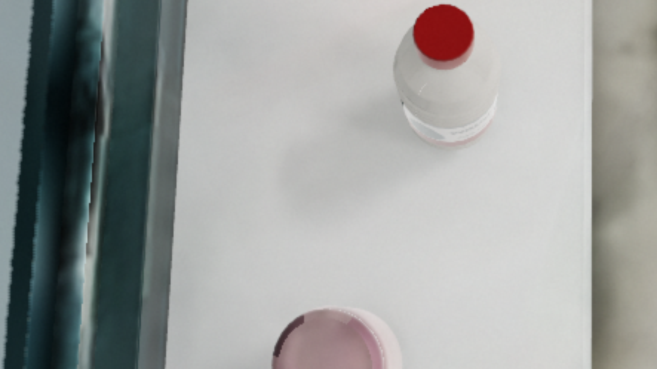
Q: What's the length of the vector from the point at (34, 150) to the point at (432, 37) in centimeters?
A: 25.5 cm
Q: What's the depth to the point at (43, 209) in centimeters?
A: 69.0 cm
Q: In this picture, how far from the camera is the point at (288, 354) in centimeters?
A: 66.0 cm
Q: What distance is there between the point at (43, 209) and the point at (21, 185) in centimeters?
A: 3.8 cm
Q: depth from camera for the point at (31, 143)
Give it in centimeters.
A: 66.8 cm
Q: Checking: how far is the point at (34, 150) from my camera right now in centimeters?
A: 67.3 cm
